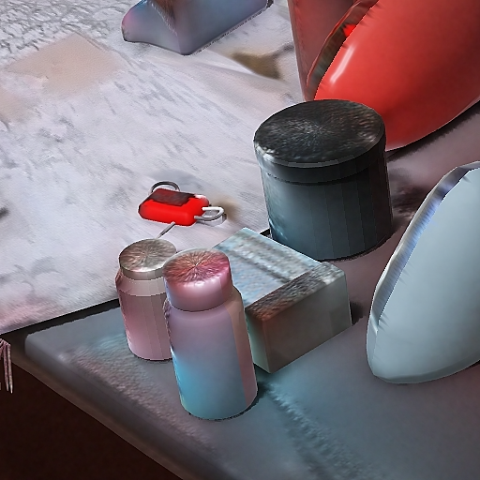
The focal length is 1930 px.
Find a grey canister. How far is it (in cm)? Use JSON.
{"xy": [352, 218], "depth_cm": 153.6}
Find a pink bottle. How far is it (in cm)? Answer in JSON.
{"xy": [226, 391], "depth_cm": 139.2}
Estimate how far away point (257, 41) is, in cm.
189.5
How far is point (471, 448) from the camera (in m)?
1.341
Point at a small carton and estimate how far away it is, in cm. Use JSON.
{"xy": [324, 317], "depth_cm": 145.7}
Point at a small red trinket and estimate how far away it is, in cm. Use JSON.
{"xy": [177, 213], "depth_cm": 162.4}
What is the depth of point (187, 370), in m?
1.386
